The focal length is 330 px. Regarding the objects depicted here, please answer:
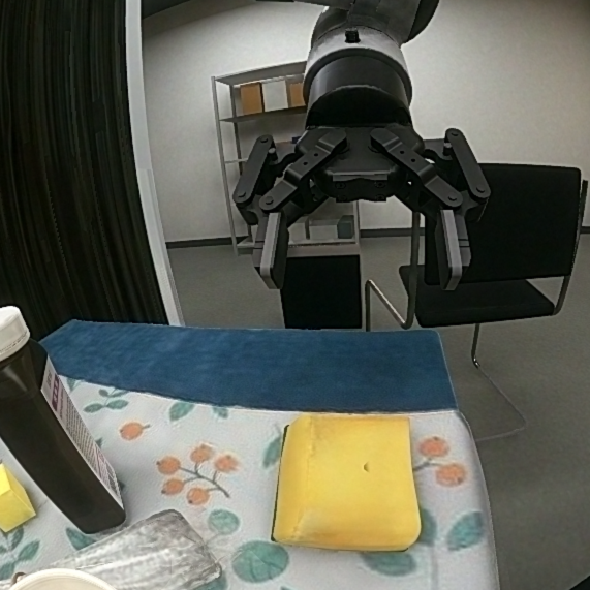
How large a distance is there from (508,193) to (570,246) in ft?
0.841

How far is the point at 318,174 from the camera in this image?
185 mm

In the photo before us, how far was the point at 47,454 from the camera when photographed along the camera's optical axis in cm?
13.3

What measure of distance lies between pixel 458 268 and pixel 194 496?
22.6 cm

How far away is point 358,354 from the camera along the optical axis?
0.349 metres

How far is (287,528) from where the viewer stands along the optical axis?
154 mm

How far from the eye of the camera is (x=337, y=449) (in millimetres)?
197

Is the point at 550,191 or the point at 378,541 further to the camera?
the point at 550,191

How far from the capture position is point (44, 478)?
0.440 feet

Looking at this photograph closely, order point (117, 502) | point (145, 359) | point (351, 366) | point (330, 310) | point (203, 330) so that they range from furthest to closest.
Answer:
point (330, 310)
point (203, 330)
point (145, 359)
point (351, 366)
point (117, 502)

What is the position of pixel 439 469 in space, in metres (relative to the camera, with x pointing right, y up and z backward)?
(0.101, -0.126, -0.200)

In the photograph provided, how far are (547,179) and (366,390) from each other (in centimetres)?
72.5

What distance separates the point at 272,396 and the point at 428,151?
0.804ft

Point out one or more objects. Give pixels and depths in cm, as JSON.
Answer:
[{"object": "dark bottle", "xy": [10, 399], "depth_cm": 11.7}, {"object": "yellow cube", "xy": [2, 489], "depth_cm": 14.9}, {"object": "yellow sponge", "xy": [320, 499], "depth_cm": 16.4}]

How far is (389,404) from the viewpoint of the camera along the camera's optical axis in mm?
274

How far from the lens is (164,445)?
25.0 centimetres

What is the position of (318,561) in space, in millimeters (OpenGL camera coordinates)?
(13, -158, -153)

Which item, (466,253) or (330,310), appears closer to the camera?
(466,253)
